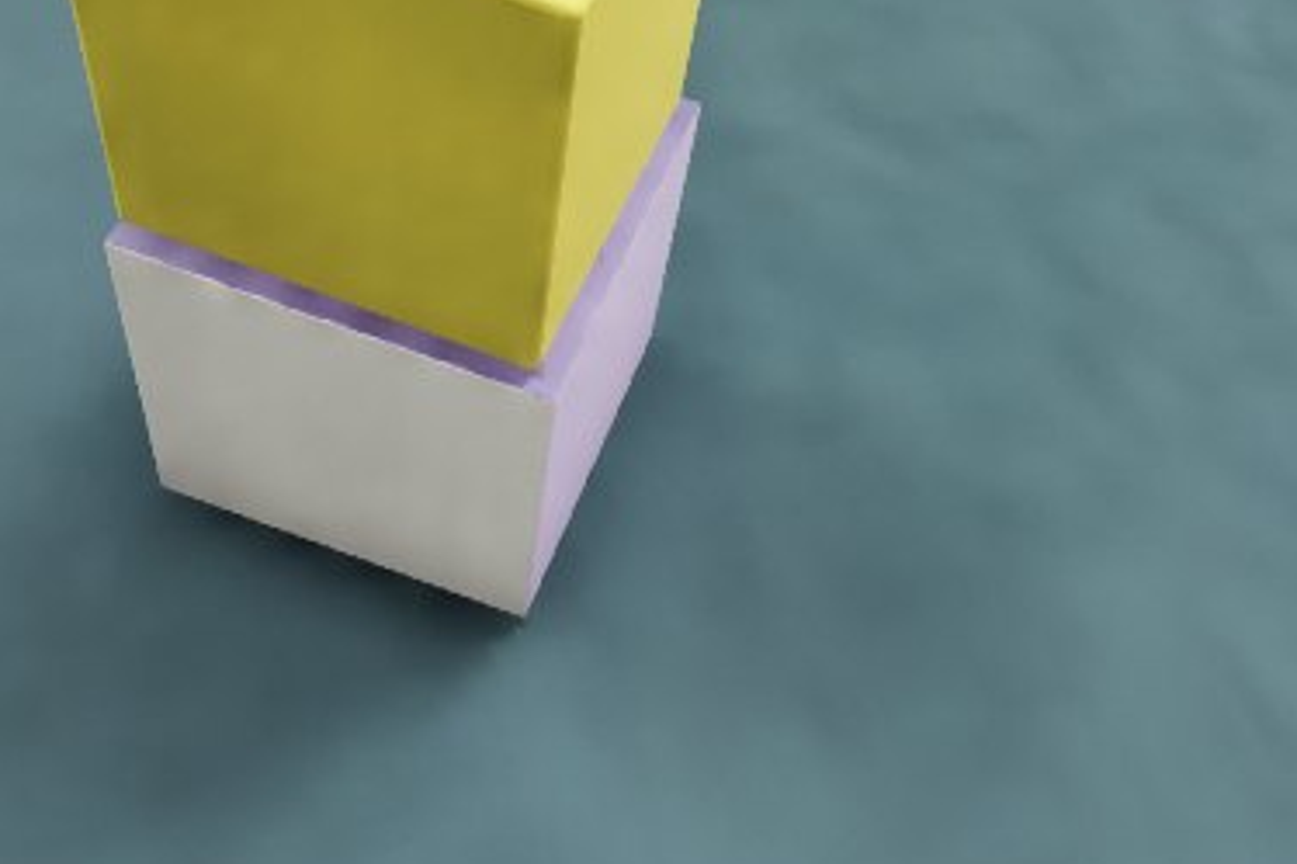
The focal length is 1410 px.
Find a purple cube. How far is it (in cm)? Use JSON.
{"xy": [383, 473], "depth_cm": 11.9}
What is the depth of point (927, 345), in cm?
16.2
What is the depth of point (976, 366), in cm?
16.2
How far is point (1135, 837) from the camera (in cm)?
12.9
